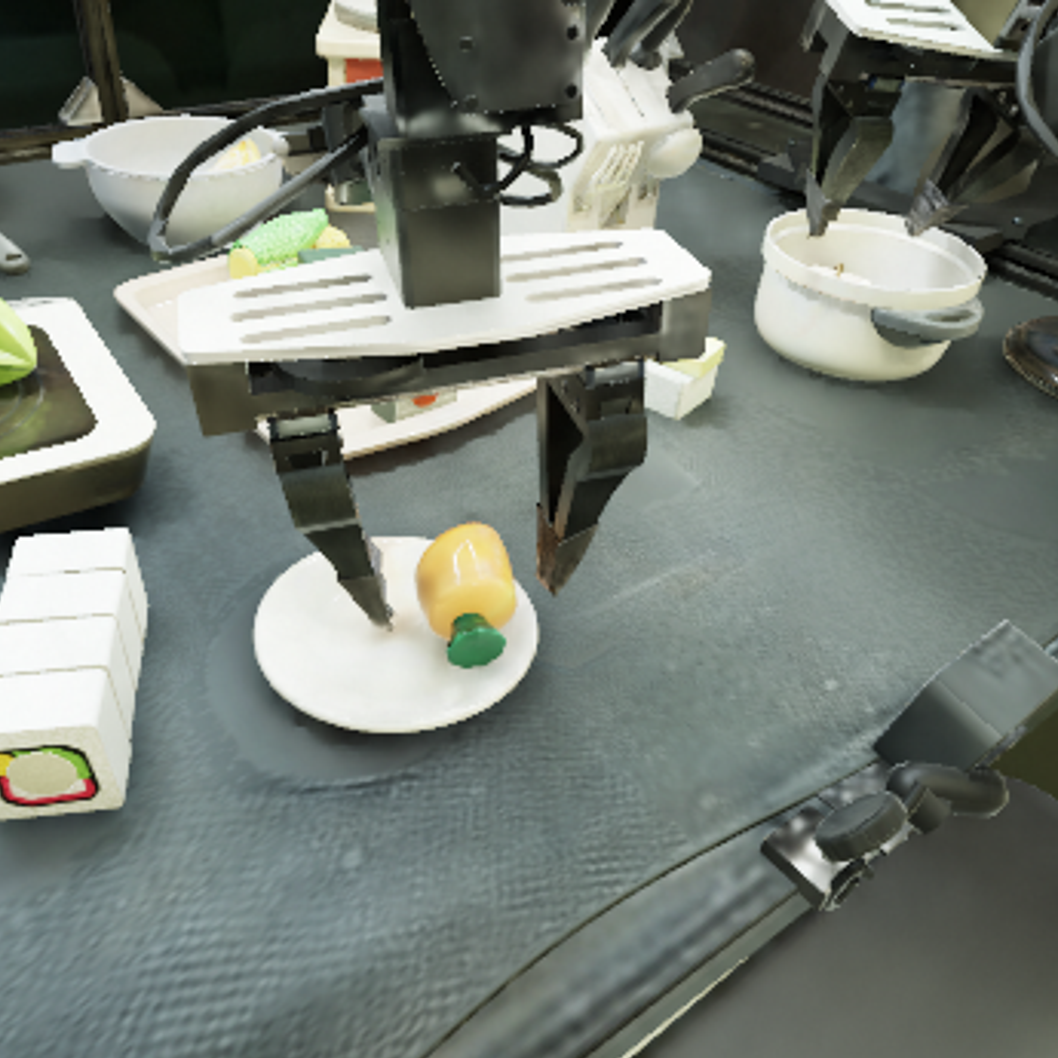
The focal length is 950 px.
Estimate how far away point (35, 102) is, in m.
0.725
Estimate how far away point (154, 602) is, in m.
0.355
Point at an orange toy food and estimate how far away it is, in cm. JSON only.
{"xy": [464, 611], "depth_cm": 32.4}
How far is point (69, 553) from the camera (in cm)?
31.7
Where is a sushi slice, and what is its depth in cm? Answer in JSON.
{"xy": [4, 651], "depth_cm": 28.0}
